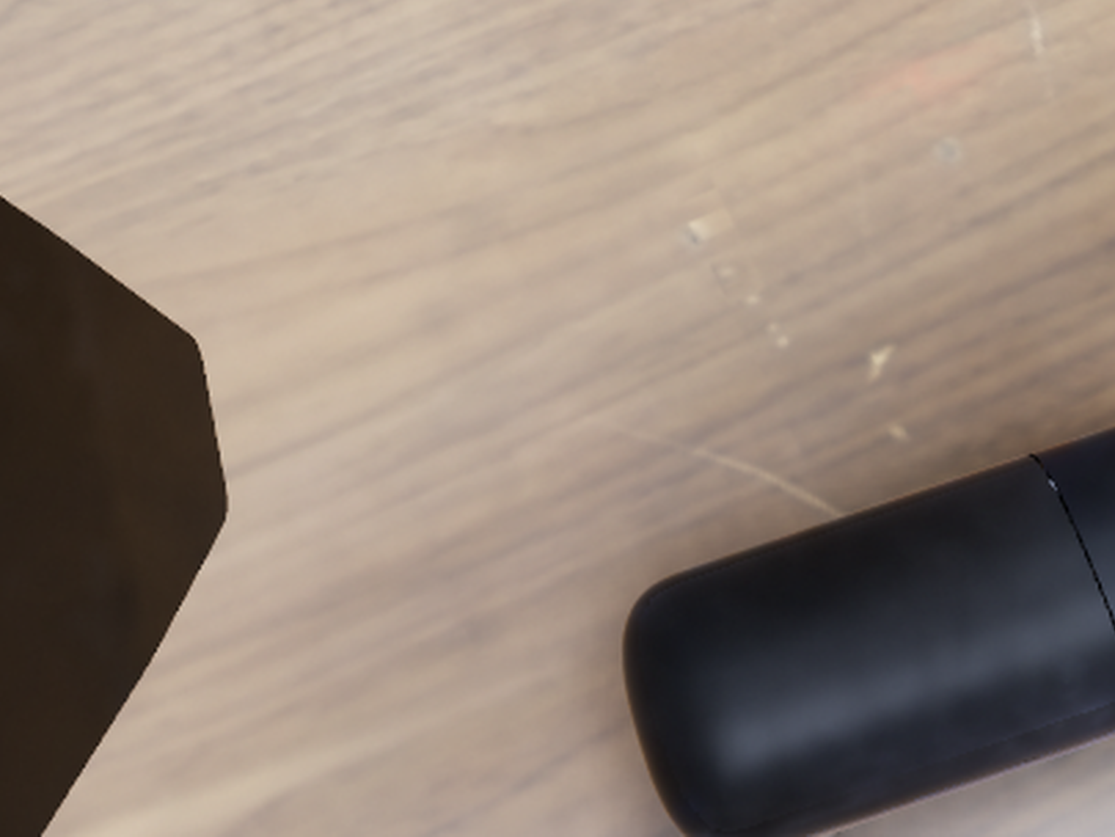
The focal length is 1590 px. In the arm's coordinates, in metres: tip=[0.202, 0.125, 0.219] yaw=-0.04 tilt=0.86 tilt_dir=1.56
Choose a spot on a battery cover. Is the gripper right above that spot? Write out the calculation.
Battery cover: at (750, 659)
Going straight down, the gripper lands at: (784, 740)
Offset right in the picture ≈ -0.005 m
Offset up in the picture ≈ 0.011 m
Picture right, in the arm's axes = (cos(yaw), sin(yaw)) = (cos(-0.04), sin(-0.04)) = (0.999, -0.040)
Picture up, in the arm's axes = (-sin(yaw), cos(yaw)) = (0.040, 0.999)
Move = offset right · picture right + offset up · picture up = -0.005 · (0.999, -0.040) + 0.011 · (0.040, 0.999) = (-0.005, 0.011) m
Goal = tip + move = (0.202, 0.125) + (-0.005, 0.011) = (0.197, 0.136) m
Distance to move = √((-0.005)² + 0.011²) = 0.012 m
Lined up (within 0.02 m)? 0.012 < 0.02, so yes
